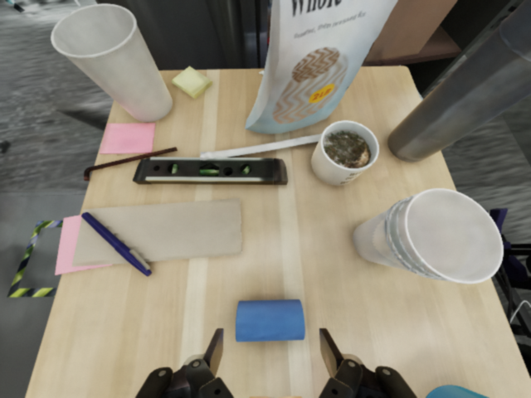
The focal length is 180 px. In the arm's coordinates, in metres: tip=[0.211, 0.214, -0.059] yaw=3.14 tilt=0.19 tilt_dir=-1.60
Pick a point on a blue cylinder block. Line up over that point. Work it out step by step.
Blue cylinder block: at (248, 327)
Where the gripper would land: (270, 322)
Gap right in the picture ≈ -0.024 m
Gap up in the picture ≈ -0.004 m
Picture right, in the arm's axes = (cos(yaw), sin(yaw)) = (cos(3.14), sin(3.14)) = (-1.000, 0.002)
Picture up, in the arm's axes = (-sin(yaw), cos(yaw)) = (-0.002, -1.000)
Move = gap right × picture right + gap up × picture up = -0.024 × (-1.000, 0.002) + (-0.004) × (-0.002, -1.000) = (0.024, 0.004) m
Target = tip + move = (0.211, 0.214) + (0.024, 0.004) = (0.235, 0.218) m
Distance to move = √(0.024² + 0.004²) = 0.024 m
Already lined up (within 0.02 m)? 0.024 ≥ 0.02, so no
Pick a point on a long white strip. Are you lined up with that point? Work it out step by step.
Long white strip: at (248, 150)
Where the gripper would land: (270, 322)
Gap right in the picture ≈ -0.032 m
Gap up in the picture ≈ 0.232 m
Picture right, in the arm's axes = (cos(yaw), sin(yaw)) = (cos(3.14), sin(3.14)) = (-1.000, 0.002)
Picture up, in the arm's axes = (-sin(yaw), cos(yaw)) = (-0.002, -1.000)
Move = gap right × picture right + gap up × picture up = -0.032 × (-1.000, 0.002) + 0.232 × (-0.002, -1.000) = (0.032, -0.232) m
Target = tip + move = (0.211, 0.214) + (0.032, -0.232) = (0.243, -0.018) m
Distance to move = √(0.032² + (-0.232)²) = 0.234 m
Lined up (within 0.02 m)? 0.234 ≥ 0.02, so no
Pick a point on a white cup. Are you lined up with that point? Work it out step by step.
White cup: at (90, 42)
Where the gripper would land: (270, 322)
Gap right in the picture ≈ -0.257 m
Gap up in the picture ≈ 0.362 m
Picture right, in the arm's axes = (cos(yaw), sin(yaw)) = (cos(3.14), sin(3.14)) = (-1.000, 0.002)
Picture up, in the arm's axes = (-sin(yaw), cos(yaw)) = (-0.002, -1.000)
Move = gap right × picture right + gap up × picture up = -0.257 × (-1.000, 0.002) + 0.362 × (-0.002, -1.000) = (0.256, -0.363) m
Target = tip + move = (0.211, 0.214) + (0.256, -0.363) = (0.467, -0.149) m
Distance to move = √(0.256² + (-0.363)²) = 0.444 m
Lined up (within 0.02 m)? 0.444 ≥ 0.02, so no
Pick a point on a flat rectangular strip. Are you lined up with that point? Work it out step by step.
Flat rectangular strip: at (136, 226)
Where the gripper would land: (270, 322)
Gap right in the picture ≈ -0.194 m
Gap up in the picture ≈ 0.110 m
Picture right, in the arm's axes = (cos(yaw), sin(yaw)) = (cos(3.14), sin(3.14)) = (-1.000, 0.002)
Picture up, in the arm's axes = (-sin(yaw), cos(yaw)) = (-0.002, -1.000)
Move = gap right × picture right + gap up × picture up = -0.194 × (-1.000, 0.002) + 0.110 × (-0.002, -1.000) = (0.194, -0.110) m
Target = tip + move = (0.211, 0.214) + (0.194, -0.110) = (0.405, 0.104) m
Distance to move = √(0.194² + (-0.110)²) = 0.223 m
Lined up (within 0.02 m)? 0.223 ≥ 0.02, so no
